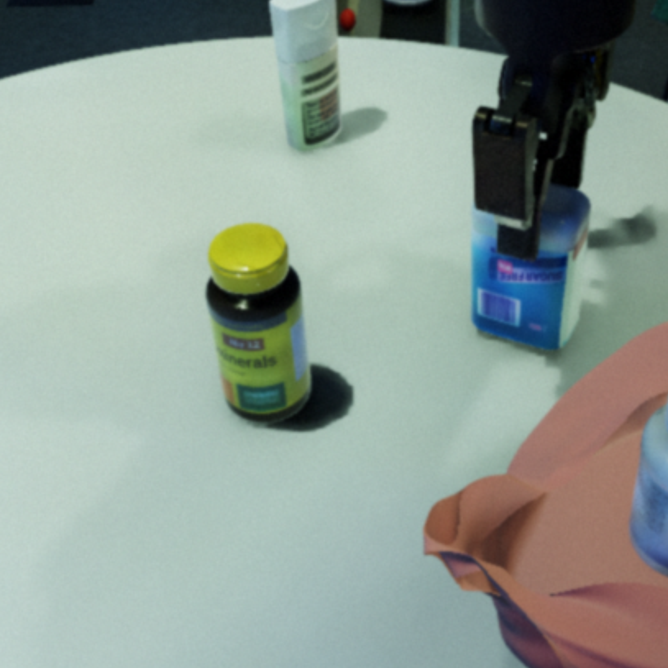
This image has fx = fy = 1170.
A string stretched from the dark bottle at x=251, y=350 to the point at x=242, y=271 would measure 4.9 cm.
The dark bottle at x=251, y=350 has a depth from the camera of 60.8 cm.
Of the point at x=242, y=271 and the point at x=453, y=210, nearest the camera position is the point at x=242, y=271.
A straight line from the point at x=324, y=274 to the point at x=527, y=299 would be 14.5 cm long.
